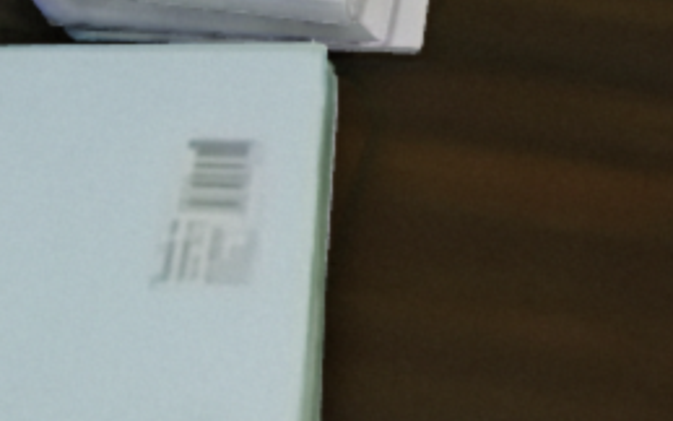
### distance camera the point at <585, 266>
roughly 0.302 meters

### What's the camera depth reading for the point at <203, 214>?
roughly 0.302 meters

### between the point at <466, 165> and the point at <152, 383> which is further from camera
the point at <466, 165>

